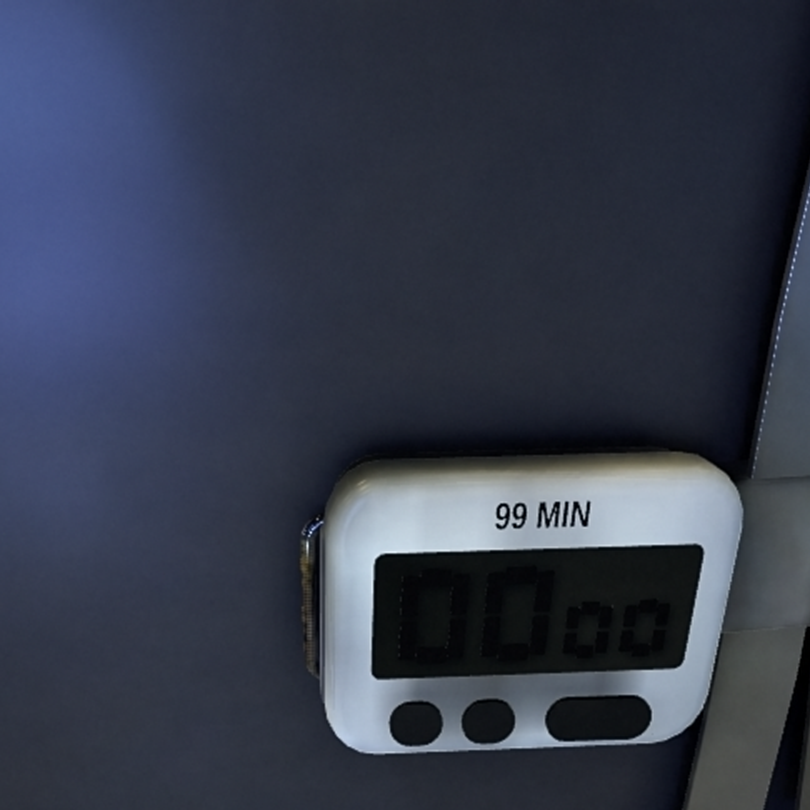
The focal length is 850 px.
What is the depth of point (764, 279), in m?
0.165
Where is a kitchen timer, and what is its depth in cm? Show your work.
Position in the image: (584, 624)
Edge pixels: (303, 605), (728, 594)
Apparent span = sqrt((728 - 303)^2 + (605 - 594)^2) = 425 px
Physical span: about 8.4 cm
Depth = focal length * physical span / apparent span = 850 * 8.4 / 425 = 16.8 cm
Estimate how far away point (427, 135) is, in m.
0.151
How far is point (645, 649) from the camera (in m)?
0.170
